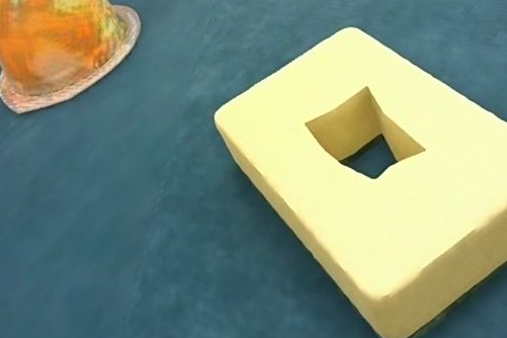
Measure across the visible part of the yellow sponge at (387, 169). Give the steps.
Actual span ≈ 7.2 cm
Edge pixels: (300, 241), (471, 102)
Span in pixels = √((471 - 300)² + (241 - 102)²) = 220 px
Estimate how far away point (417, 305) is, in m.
0.181
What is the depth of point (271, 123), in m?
0.238
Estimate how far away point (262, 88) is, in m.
0.256
